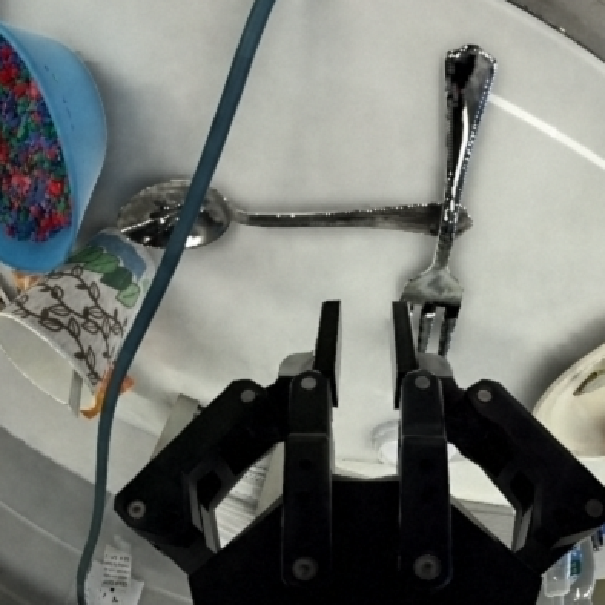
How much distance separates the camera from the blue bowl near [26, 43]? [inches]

5.5 inches

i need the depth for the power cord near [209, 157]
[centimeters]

16.0 centimeters

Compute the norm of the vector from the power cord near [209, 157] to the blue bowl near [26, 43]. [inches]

4.8 inches

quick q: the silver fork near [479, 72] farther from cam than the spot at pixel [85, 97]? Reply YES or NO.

NO

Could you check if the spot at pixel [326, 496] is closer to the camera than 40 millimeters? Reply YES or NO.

NO

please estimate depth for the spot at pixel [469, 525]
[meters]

0.084 meters

